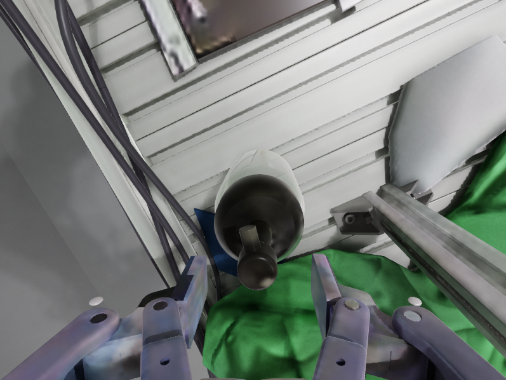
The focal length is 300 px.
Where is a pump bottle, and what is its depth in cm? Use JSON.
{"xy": [253, 230], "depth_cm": 14.0}
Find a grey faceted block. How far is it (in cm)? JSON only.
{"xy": [470, 105], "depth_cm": 26.8}
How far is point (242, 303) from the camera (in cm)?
27.9
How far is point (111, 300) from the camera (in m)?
1.16
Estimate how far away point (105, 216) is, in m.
1.09
